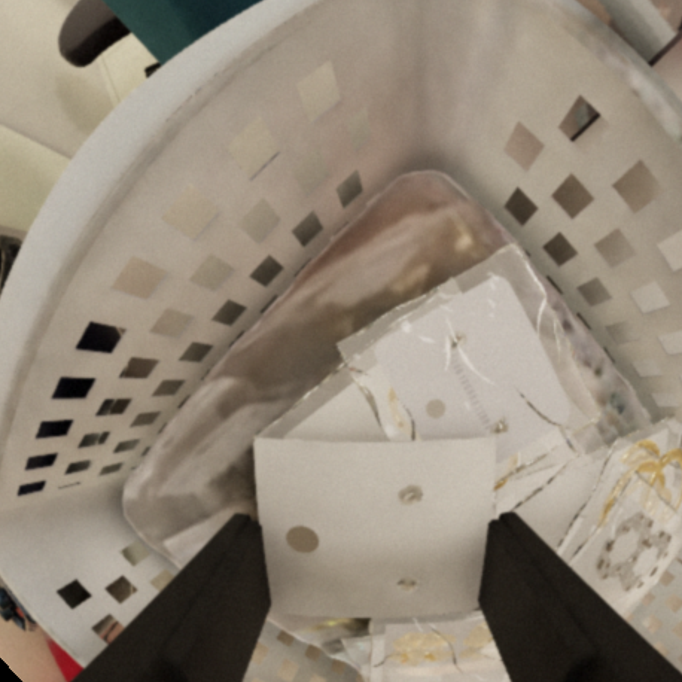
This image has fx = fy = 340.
How far from the camera would you say the small earring card @ [495, 355] is in inches? Format: JSON
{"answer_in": 2.7}
Would the point at [306, 274] be farther from the viewpoint than the white basket @ [426, 40]? Format: JSON
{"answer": true}
What distance is the point at [536, 256] from the camera at in inches? Format: JSON
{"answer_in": 3.0}
distance camera the point at [639, 343]
Use inches. Format: JSON
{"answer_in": 2.5}
The point at [252, 332] — depth in inches? Format: JSON
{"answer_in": 3.5}
